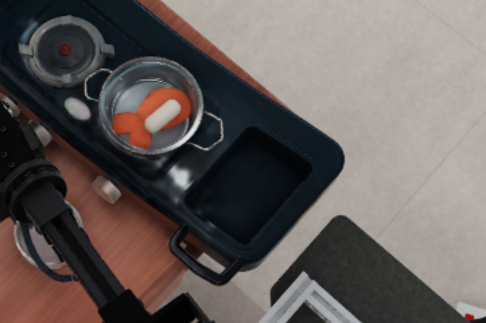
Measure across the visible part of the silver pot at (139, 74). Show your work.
Actual span ≈ 9.8 cm
Edges: (110, 137), (196, 82)
Span in the image = √((196 − 110)² + (137 − 82)²) = 102 px
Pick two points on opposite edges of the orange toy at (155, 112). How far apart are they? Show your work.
Actual span ≈ 6.7 cm
Edges: (127, 134), (182, 92)
Span in the image = √((182 − 127)² + (134 − 92)²) = 69 px
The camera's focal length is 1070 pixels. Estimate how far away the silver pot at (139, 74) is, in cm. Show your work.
Distance from the camera = focal length × actual span / span in the image = 1070 × 9.8 / 102 = 102.8 cm
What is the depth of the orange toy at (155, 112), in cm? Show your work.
Distance from the camera = focal length × actual span / span in the image = 1070 × 6.7 / 69 = 103.9 cm
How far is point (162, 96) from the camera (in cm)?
102.9
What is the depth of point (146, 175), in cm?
102.2
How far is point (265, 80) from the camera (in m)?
1.84
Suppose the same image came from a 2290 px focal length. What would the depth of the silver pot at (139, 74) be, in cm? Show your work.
Distance from the camera = focal length × actual span / span in the image = 2290 × 9.8 / 102 = 220.0 cm
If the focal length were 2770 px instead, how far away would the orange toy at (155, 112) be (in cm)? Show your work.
Distance from the camera = focal length × actual span / span in the image = 2770 × 6.7 / 69 = 269.0 cm
